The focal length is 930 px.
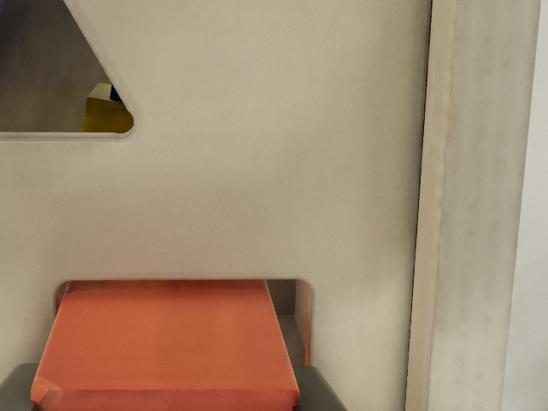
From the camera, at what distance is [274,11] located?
117 millimetres

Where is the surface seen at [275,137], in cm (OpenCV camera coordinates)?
(0.0, -0.9, 12.1)

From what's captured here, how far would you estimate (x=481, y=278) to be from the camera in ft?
0.376

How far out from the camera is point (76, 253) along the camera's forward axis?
0.400 feet

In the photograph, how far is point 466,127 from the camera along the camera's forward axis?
110mm

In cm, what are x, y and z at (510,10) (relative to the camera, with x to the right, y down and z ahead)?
(2.6, -2.2, 10.7)

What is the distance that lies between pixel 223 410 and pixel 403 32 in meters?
0.053

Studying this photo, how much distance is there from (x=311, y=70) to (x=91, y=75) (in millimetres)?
123

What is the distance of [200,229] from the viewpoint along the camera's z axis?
0.403 ft

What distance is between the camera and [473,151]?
11.1 cm

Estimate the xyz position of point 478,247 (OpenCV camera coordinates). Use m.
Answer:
(0.024, 0.005, 0.114)

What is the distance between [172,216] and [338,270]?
24 millimetres

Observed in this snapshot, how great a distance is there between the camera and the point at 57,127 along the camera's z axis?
0.233 meters

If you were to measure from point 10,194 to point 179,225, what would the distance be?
2.3 centimetres

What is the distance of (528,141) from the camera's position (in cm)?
26.1

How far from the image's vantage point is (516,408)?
0.280 metres

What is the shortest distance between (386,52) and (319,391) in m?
0.044
